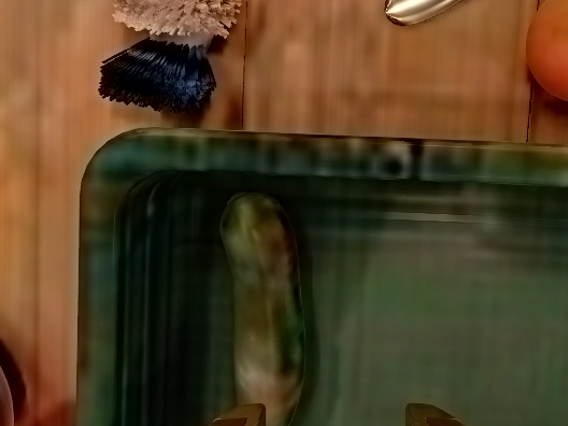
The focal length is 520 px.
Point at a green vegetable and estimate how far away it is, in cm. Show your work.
Pixel: (259, 372)
Opposite edges: (234, 331), (304, 324)
Span in the image = sqrt((304 - 234)^2 + (331 - 324)^2) = 70 px
Real span: about 3.4 cm
Depth = focal length * real span / span in the image = 520 * 3.4 / 70 = 25.3 cm
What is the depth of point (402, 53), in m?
0.270
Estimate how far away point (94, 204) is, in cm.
20.2
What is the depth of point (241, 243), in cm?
23.8
